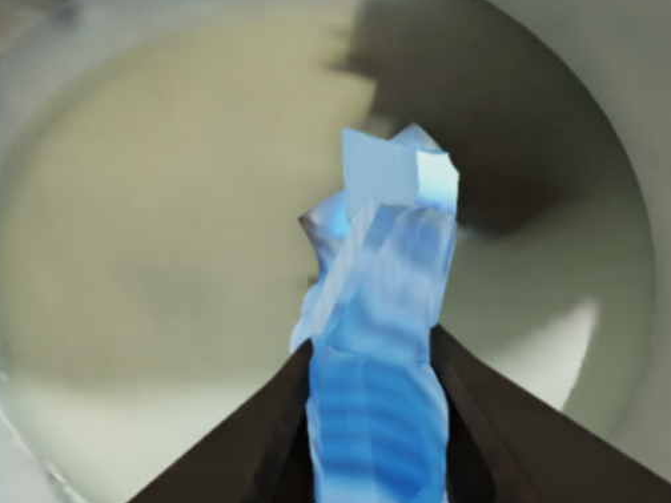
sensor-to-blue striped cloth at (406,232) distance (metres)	0.091
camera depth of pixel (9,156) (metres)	0.169
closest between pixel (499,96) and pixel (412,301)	pixel (412,301)
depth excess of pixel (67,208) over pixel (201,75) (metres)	0.026
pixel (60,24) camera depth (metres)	0.149
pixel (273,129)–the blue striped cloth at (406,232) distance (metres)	0.089
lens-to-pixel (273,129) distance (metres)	0.152
